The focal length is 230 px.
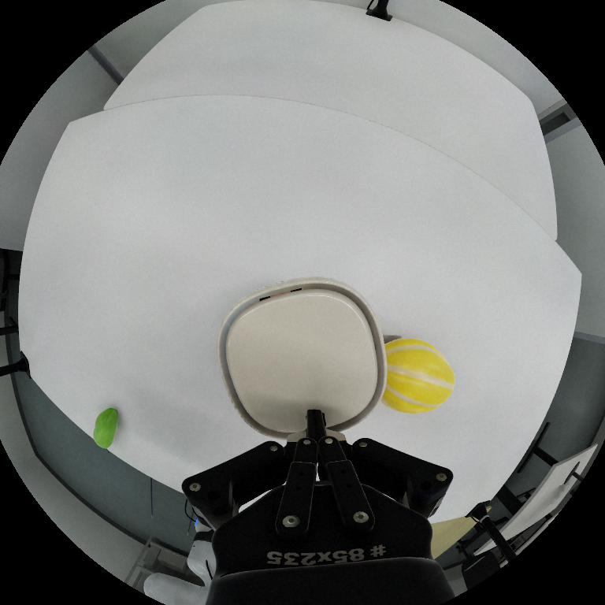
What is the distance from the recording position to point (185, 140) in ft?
0.926

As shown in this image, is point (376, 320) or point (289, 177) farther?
point (289, 177)

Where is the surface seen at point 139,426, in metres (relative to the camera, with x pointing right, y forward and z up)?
(-0.317, 0.318, -0.241)

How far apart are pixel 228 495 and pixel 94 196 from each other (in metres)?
0.529

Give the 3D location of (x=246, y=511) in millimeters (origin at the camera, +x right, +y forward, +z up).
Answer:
(-22, 62, -83)

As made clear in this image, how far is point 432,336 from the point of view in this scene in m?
0.304

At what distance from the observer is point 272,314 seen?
0.161m

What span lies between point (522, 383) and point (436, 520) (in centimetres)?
43.7

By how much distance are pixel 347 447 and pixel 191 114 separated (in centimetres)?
50.4

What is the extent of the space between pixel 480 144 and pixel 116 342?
0.788 meters

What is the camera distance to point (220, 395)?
31.1cm

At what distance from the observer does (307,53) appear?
10.52 inches

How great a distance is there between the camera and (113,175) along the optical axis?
0.933 feet

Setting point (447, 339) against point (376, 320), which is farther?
point (447, 339)

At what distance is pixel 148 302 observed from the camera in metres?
0.301

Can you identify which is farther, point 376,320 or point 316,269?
point 316,269

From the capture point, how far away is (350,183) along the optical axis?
28.9 centimetres

